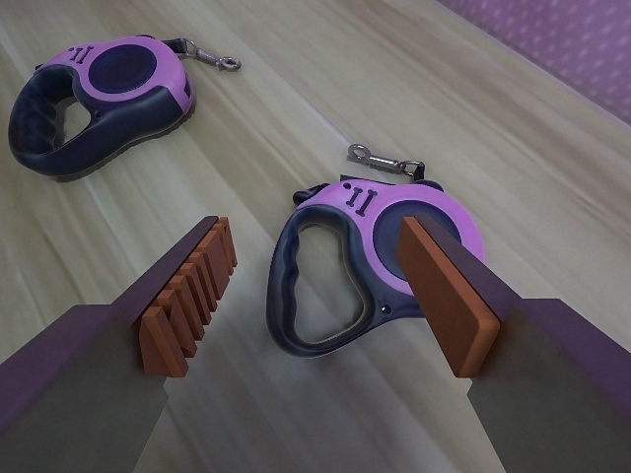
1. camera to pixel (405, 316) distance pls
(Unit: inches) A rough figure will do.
That's 5 in.
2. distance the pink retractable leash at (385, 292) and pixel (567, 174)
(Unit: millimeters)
~175 mm
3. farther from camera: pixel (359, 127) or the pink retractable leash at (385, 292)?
Pixel (359, 127).
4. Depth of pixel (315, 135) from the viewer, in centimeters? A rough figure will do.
Estimated at 19 cm.
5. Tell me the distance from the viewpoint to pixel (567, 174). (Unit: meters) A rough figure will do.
The camera is 0.18 m from pixel (567, 174).
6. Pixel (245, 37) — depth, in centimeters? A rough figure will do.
It's roughly 23 cm from the lens.
